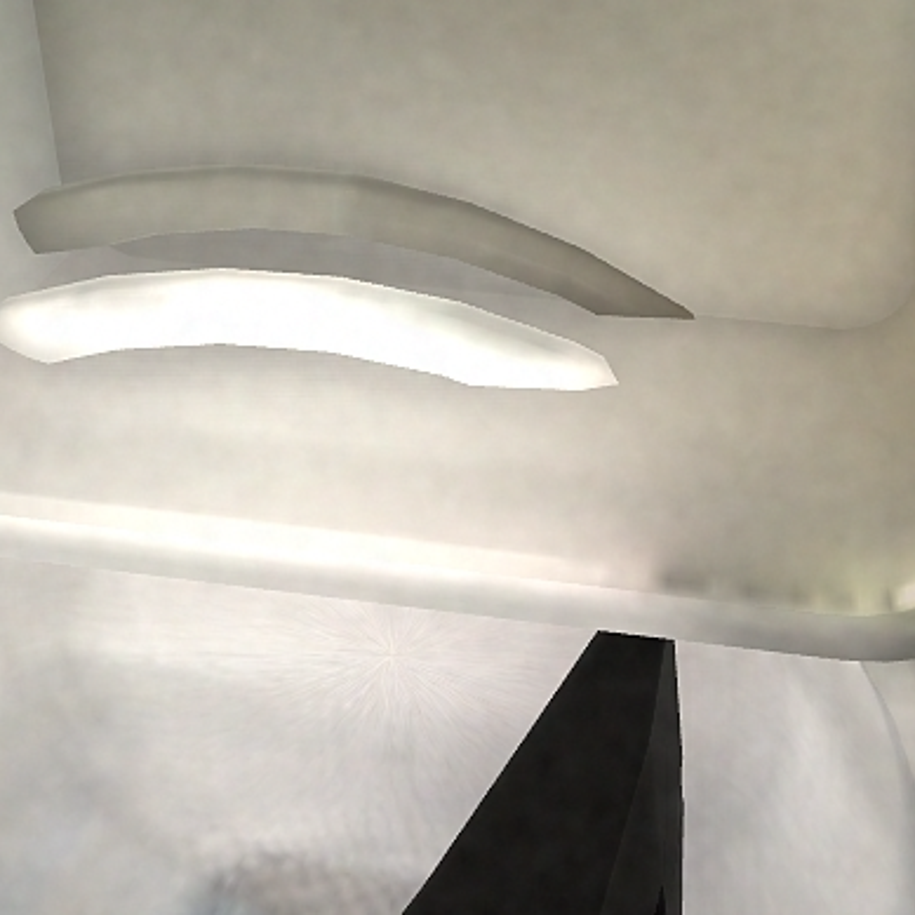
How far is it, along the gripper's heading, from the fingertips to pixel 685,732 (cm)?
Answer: 1.1 centimeters
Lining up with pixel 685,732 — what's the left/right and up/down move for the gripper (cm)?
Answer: left: 1.1 centimeters; down: 1.5 centimeters
